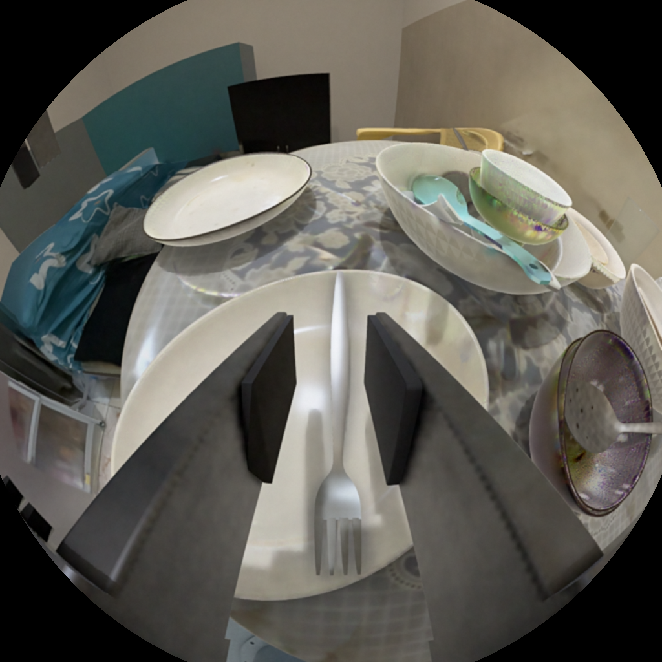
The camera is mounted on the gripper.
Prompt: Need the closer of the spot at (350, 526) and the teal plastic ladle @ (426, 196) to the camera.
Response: spot at (350, 526)

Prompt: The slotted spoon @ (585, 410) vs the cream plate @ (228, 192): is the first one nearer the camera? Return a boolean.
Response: true

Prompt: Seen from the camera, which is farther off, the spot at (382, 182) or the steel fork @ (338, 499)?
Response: spot at (382, 182)

